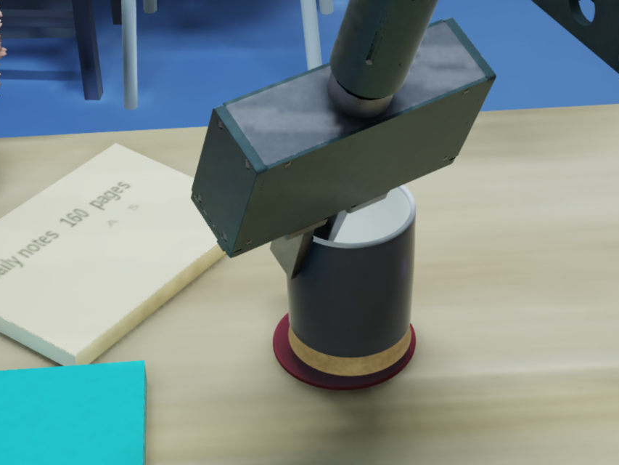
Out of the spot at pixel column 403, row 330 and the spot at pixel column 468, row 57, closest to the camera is the spot at pixel column 468, row 57.
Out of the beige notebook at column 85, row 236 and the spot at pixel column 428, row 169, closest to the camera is the spot at pixel column 428, row 169.
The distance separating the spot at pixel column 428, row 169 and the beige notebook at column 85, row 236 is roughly 29.6 cm.
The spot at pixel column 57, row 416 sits 101.7 cm from the camera.
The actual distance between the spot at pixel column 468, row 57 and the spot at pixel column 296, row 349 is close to 24.0 cm.
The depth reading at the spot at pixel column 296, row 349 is 105.9 cm.
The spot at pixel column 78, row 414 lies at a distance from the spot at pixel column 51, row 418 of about 1.6 cm.
